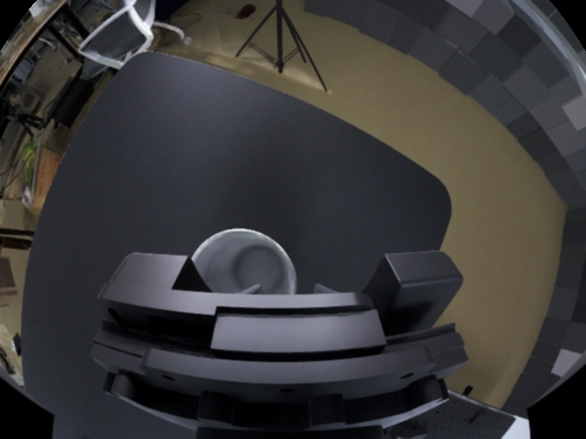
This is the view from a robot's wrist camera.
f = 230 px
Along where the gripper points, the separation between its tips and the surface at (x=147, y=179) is 7.0 in.
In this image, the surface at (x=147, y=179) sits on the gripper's left.
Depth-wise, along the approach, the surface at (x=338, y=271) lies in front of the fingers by 3.8 in.
